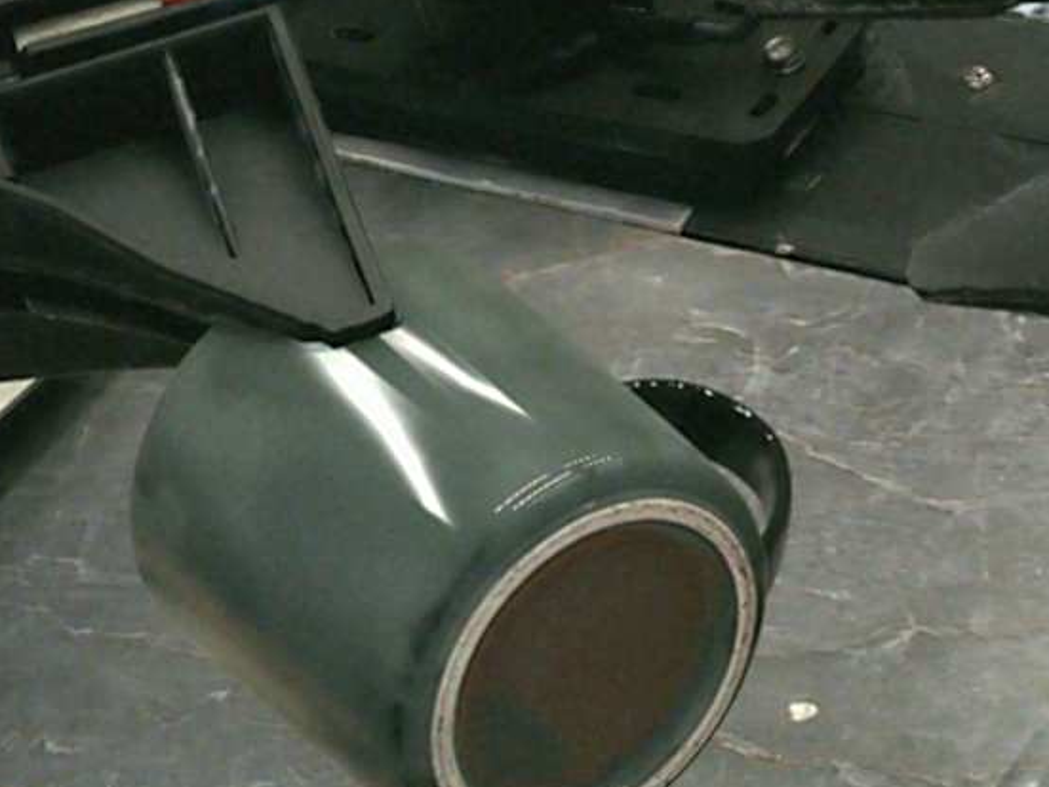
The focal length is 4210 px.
width check, the dark grey green mug at (377, 566) vs 60 mm: is it wider
A: Yes B: No

A: Yes

Quick one: depth of the dark grey green mug at (377, 566)?
A: 732 mm B: 2815 mm C: 1436 mm

A: 732 mm

